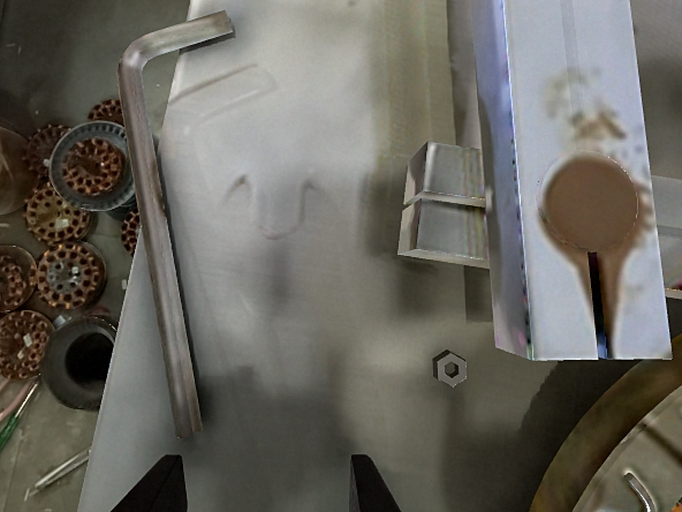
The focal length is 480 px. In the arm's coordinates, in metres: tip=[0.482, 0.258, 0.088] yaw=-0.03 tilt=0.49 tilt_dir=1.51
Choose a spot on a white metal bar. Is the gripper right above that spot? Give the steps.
White metal bar: pixel (611, 232)
Spot straight below the gripper: (281, 395)
Gap right in the image ≈ 0.070 m
Gap up in the image ≈ 0.045 m
Image right, in the arm's axes = (cos(yaw), sin(yaw)) = (cos(-0.03), sin(-0.03)) = (1.000, -0.030)
Image up, in the arm's axes = (-sin(yaw), cos(yaw)) = (0.030, 1.000)
Move = gap right × image right + gap up × image up = 0.070 × (1.000, -0.030) + 0.045 × (0.030, 1.000) = (0.071, 0.043) m
Target = tip + move = (0.482, 0.258) + (0.071, 0.043) = (0.553, 0.301) m
Length of the move = √(0.071² + 0.043²) = 0.083 m
Lined up (within 0.02 m)? 0.083 ≥ 0.02, so no
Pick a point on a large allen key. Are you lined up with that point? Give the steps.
Large allen key: pixel (179, 38)
Spot straight below the gripper: (281, 395)
Gap right in the image ≈ -0.033 m
Gap up in the image ≈ 0.110 m
Image right, in the arm's axes = (cos(yaw), sin(yaw)) = (cos(-0.03), sin(-0.03)) = (1.000, -0.030)
Image up, in the arm's axes = (-sin(yaw), cos(yaw)) = (0.030, 1.000)
Move = gap right × image right + gap up × image up = -0.033 × (1.000, -0.030) + 0.110 × (0.030, 1.000) = (-0.030, 0.111) m
Target = tip + move = (0.482, 0.258) + (-0.030, 0.111) = (0.452, 0.369) m
Length of the move = √((-0.030)² + 0.111²) = 0.115 m
Lined up (within 0.02 m)? 0.115 ≥ 0.02, so no
